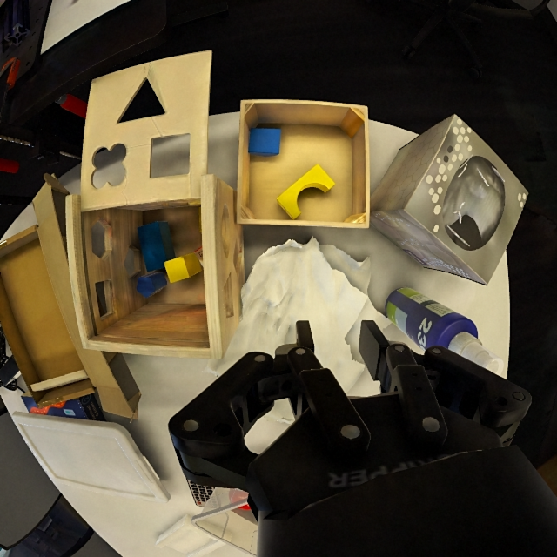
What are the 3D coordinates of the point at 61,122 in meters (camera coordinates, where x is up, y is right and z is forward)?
(0.261, -0.363, 0.318)

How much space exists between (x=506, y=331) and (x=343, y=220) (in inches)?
13.28

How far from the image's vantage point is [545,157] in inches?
37.78

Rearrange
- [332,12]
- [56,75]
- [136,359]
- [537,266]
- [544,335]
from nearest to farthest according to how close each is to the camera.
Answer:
[56,75] → [136,359] → [332,12] → [537,266] → [544,335]

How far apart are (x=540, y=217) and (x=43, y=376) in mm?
1996

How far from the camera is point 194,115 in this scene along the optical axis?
0.188m

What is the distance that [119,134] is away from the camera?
0.624 ft

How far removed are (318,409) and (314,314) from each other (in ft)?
0.829

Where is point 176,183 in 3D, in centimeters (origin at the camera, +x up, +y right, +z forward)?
(7.3, -7.9, 19.8)

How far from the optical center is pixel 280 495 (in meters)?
0.054

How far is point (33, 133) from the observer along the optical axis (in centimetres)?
20.7

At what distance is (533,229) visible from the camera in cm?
103.6

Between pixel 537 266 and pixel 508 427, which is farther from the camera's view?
pixel 537 266

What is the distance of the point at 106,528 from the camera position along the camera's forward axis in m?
0.482

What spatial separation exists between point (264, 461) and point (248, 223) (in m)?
0.230

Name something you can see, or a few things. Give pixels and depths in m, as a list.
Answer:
- wooden shape sorter box (204, 299): 0.341 m
- blue block (267, 137): 0.292 m
- chair (444, 9): 0.689 m
- yellow block (318, 179): 0.287 m
- grey tissue box (438, 197): 0.195 m
- white lid (124, 466): 0.354 m

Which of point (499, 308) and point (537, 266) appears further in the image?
point (537, 266)

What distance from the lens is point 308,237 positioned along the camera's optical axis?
1.091 feet
